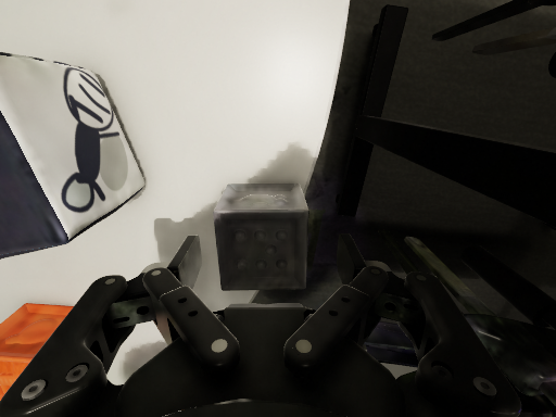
the surface at (2, 39) forward separation from the jaw tips along the gripper's axis	2.7 cm.
depth at the surface at (189, 133)	18.4 cm.
fingertip distance (the surface at (105, 100))	13.4 cm.
gripper line to the surface at (2, 39), vertical (wrist cam)	Up: 12.0 cm.
TCP correction for the surface at (189, 133)	Left: 5.5 cm, up: 6.6 cm.
side offset from the jaws to the surface at (2, 39)	Left: 16.0 cm.
